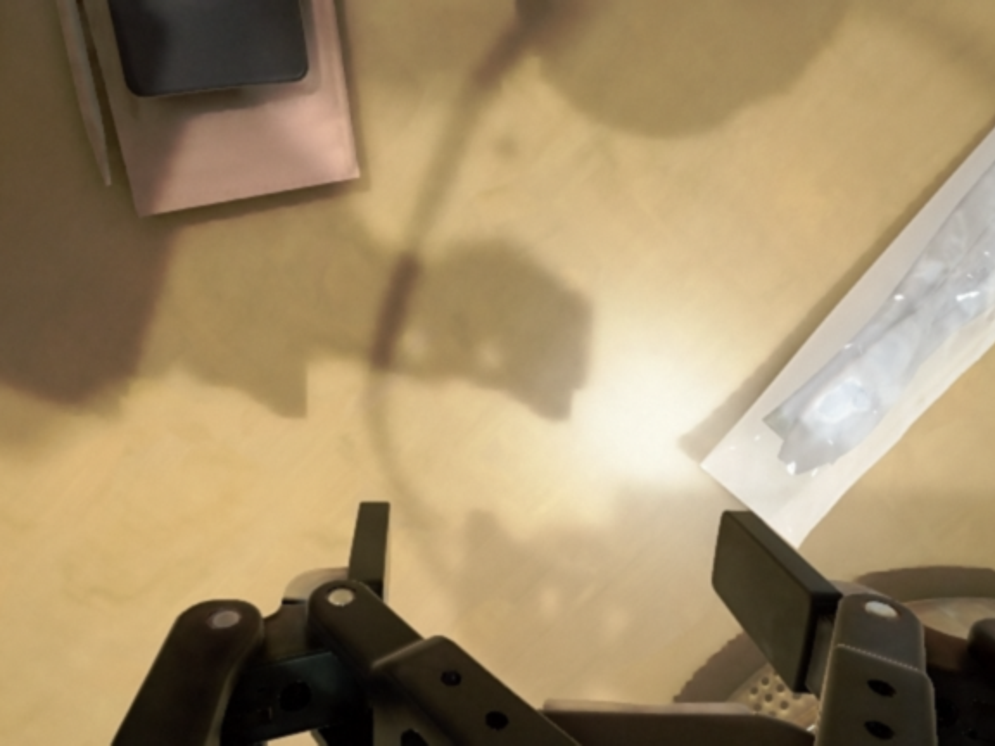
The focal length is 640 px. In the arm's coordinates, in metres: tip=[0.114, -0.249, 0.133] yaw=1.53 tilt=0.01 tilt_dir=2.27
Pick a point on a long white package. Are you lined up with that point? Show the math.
Long white package: at (935, 311)
Spot straight below the gripper: (511, 451)
Error right in the image ≈ 0.123 m
Error up in the image ≈ 0.054 m
Image right, in the arm's axes = (cos(yaw), sin(yaw)) = (cos(1.53), sin(1.53)) = (0.041, 0.999)
Image up, in the arm's axes = (-sin(yaw), cos(yaw)) = (-0.999, 0.041)
Move = error right · image right + error up · image up = 0.123 · (0.041, 0.999) + 0.054 · (-0.999, 0.041) = (-0.049, 0.125) m
Goal = tip + move = (0.114, -0.249) + (-0.049, 0.125) = (0.065, -0.124) m
Length of the move = √((-0.049)² + 0.125²) = 0.134 m
Lined up (within 0.02 m)? 0.134 ≥ 0.02, so no
